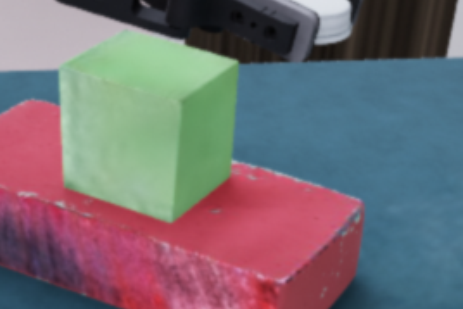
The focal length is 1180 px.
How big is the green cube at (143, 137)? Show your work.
Real size ≈ 9.9 cm
Edge pixels: (138, 211), (151, 36)
Apparent size = √((151 - 138)² + (211 - 36)²) = 175 px
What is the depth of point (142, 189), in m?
0.614
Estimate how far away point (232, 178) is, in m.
0.668
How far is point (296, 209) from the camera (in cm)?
64.3
